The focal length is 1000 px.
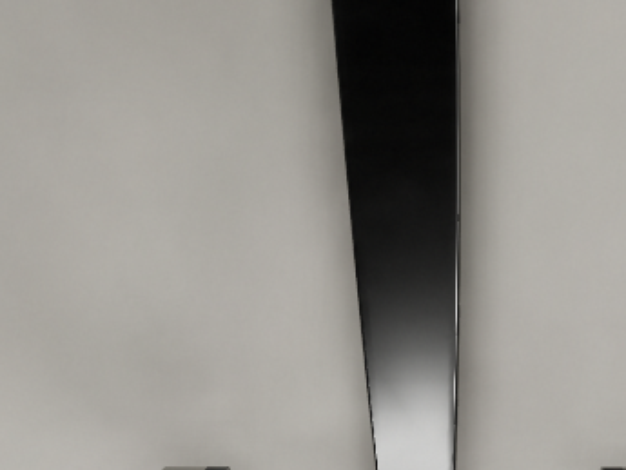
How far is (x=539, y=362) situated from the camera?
0.376ft

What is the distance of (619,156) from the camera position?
0.099 metres

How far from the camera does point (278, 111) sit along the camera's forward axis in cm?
10.1

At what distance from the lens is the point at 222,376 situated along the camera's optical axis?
121 mm

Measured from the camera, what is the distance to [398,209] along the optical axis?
10.1cm

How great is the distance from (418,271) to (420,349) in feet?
0.035

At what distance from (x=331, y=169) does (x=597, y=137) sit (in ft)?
0.090

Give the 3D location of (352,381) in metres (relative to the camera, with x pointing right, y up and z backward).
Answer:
(0.005, -0.018, -0.120)

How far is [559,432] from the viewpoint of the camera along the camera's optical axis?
0.396ft

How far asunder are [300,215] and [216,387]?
2.7 cm

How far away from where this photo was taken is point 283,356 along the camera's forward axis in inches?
4.67

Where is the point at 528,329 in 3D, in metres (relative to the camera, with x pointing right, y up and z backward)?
(0.025, -0.011, -0.112)

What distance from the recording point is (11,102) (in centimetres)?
10.4
